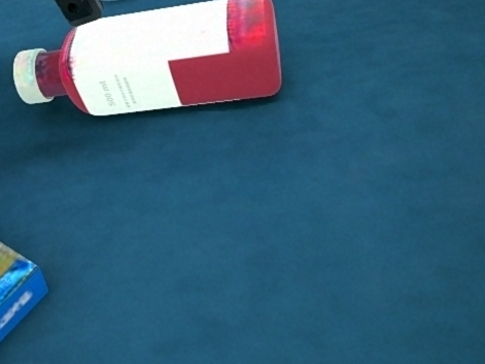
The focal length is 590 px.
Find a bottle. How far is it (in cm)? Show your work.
Pixel: (192, 54)
Endpoints: (36, 77), (277, 42)
Apparent size = √((277 − 36)² + (77 − 42)²) = 244 px
True size ≈ 17.3 cm
Distance from the camera = focal length × true size / apparent size = 590 × 17.3 / 244 = 41.8 cm
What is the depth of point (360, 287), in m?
0.29
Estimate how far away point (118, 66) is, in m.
0.40
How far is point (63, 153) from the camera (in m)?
0.41
